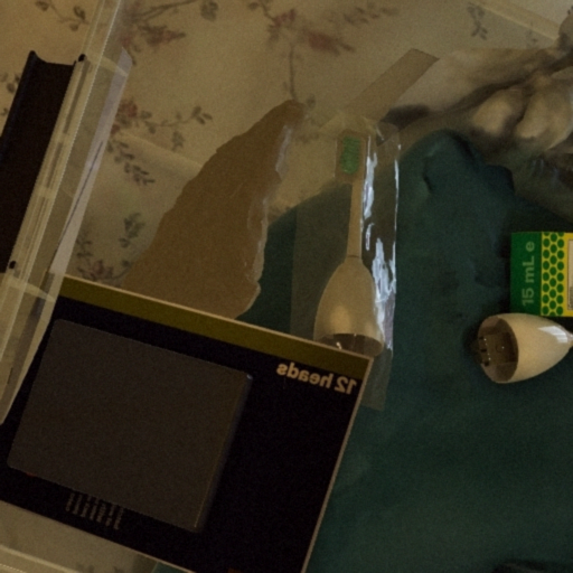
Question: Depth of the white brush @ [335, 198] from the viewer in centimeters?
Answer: 90.0 cm

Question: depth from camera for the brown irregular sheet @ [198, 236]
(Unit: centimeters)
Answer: 96.6 cm

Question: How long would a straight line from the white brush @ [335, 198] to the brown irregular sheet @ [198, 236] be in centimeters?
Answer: 10.2 cm

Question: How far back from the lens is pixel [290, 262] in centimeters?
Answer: 102.1 cm

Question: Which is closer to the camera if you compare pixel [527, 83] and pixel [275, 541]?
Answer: pixel [275, 541]

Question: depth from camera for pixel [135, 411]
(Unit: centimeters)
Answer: 88.3 cm

